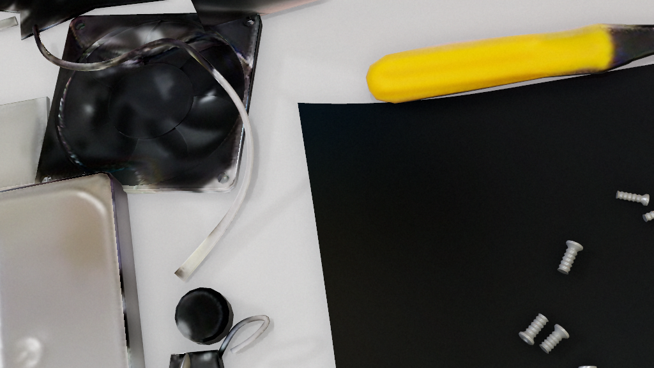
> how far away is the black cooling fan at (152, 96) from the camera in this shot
The depth of the black cooling fan at (152, 96) is 356 millimetres.
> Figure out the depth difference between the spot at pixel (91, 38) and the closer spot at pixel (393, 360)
Behind the spot at pixel (393, 360), at a greater camera distance, sits the spot at pixel (91, 38), by 52 millimetres.
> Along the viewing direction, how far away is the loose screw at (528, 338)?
From the viewpoint of this photo, the loose screw at (528, 338) is 316 millimetres away.
